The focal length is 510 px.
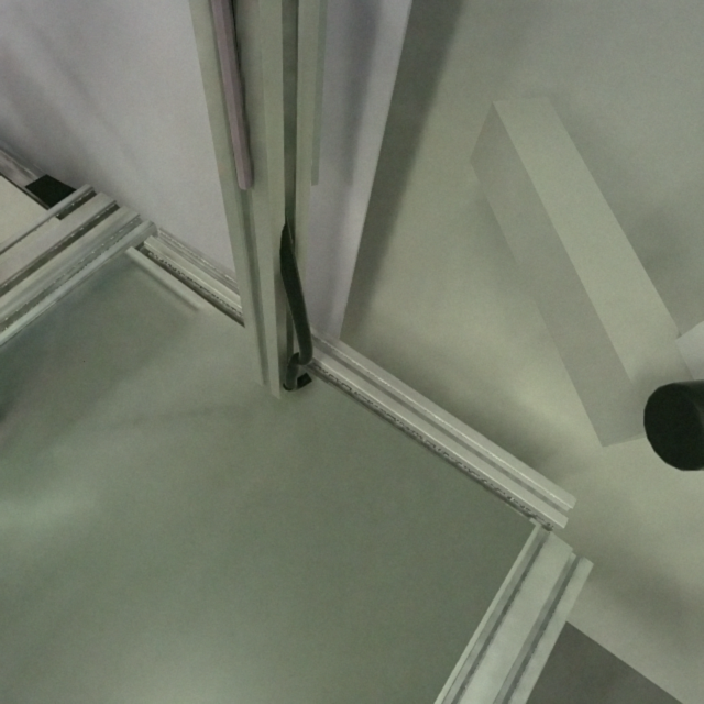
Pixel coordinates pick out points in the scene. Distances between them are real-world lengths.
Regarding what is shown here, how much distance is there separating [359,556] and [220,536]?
0.353 feet

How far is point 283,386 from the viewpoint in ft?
1.353

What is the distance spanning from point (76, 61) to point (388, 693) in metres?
0.503

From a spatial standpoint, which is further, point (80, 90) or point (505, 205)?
point (80, 90)

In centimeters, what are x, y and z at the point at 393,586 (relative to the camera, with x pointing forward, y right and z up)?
(38.6, 3.2, -17.9)

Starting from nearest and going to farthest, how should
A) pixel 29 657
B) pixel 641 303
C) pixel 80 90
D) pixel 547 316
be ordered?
1. pixel 641 303
2. pixel 547 316
3. pixel 29 657
4. pixel 80 90

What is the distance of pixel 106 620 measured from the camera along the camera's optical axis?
0.355 metres

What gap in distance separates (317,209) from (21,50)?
0.277 m

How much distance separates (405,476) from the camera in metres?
0.422

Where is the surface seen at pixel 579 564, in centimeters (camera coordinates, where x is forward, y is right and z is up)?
(40.9, 18.4, -17.2)

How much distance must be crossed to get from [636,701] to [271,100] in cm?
130.2

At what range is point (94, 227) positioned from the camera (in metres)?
0.499

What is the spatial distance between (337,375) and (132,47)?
11.13 inches

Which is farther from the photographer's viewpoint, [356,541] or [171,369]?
[171,369]

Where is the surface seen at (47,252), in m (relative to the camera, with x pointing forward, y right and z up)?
(0.473, -0.284, 0.093)

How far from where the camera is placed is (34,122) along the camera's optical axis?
472mm

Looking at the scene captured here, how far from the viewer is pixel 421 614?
38.1 cm

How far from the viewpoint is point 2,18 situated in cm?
37.5

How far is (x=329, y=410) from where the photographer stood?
0.438m

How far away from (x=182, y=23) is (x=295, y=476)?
316mm

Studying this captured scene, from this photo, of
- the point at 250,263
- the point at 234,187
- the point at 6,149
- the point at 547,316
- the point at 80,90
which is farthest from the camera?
the point at 6,149

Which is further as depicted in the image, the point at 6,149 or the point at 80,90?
the point at 6,149

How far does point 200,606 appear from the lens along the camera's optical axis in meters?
0.366
